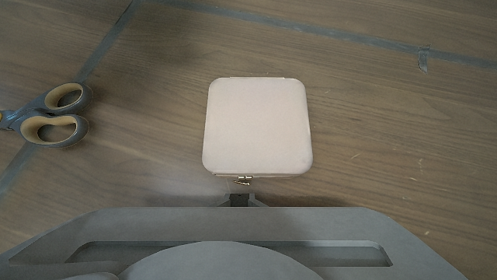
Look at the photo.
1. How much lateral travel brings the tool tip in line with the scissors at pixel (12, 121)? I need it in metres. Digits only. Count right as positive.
-0.259
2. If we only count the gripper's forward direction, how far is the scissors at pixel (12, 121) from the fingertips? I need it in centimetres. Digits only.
2.7
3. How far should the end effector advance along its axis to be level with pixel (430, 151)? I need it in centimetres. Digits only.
3.0
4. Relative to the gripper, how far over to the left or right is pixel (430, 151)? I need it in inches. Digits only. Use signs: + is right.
+8.7
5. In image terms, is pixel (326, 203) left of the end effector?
No
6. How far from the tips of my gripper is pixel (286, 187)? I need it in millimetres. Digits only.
53
